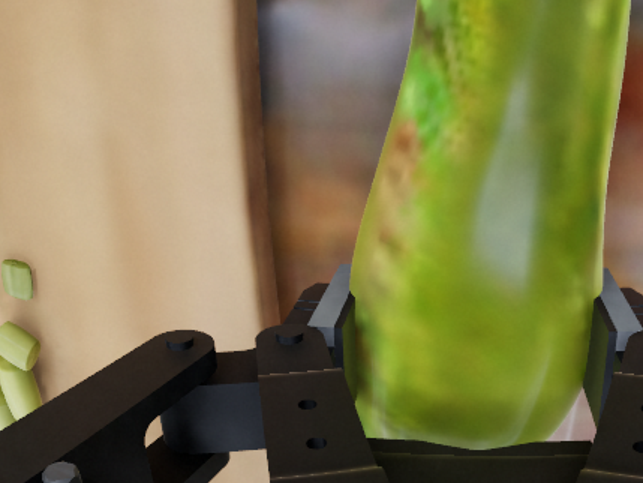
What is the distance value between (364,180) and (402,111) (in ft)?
0.166

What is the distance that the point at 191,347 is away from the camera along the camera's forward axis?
114 millimetres

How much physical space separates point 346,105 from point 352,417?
0.327ft

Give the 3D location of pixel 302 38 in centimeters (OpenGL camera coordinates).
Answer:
(-0.5, 5.0, -16.1)

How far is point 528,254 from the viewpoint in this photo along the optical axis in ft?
0.397

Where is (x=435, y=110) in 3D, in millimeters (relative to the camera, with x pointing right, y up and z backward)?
(20, 24, -118)

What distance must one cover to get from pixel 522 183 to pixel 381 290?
3.4cm

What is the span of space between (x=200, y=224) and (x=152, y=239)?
0.050ft

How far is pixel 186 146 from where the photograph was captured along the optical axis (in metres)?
0.159

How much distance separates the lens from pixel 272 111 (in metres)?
0.171

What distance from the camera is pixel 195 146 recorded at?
159 millimetres

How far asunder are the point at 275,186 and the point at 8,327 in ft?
0.307

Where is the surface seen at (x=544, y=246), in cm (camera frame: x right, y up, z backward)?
(4.1, -0.2, -12.0)

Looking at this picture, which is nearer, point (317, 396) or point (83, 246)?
point (317, 396)

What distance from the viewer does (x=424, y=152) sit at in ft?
0.396

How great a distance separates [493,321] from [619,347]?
0.024 m

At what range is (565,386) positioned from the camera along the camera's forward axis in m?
0.132

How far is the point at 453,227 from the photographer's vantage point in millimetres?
122

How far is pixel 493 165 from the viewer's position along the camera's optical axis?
11.7cm
